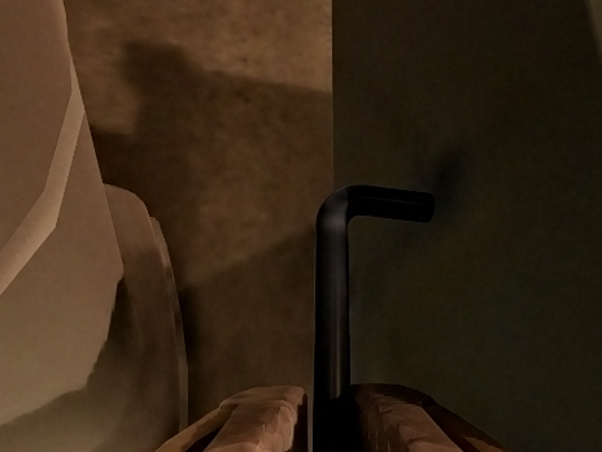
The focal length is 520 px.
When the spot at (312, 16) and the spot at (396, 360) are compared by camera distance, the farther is the spot at (312, 16).
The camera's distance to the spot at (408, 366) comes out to 13 centimetres.
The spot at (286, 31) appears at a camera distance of 100 centimetres.
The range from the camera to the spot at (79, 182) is 13 centimetres.
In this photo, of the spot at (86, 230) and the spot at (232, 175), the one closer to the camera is the spot at (86, 230).
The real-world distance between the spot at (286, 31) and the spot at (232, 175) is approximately 33 centimetres.
